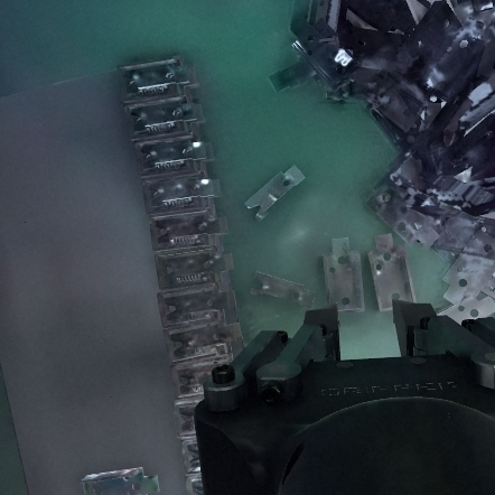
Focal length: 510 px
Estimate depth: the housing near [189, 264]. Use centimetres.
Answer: 25.6 centimeters
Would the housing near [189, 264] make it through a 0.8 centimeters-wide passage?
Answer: No
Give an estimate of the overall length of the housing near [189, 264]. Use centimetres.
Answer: 3.8 centimeters
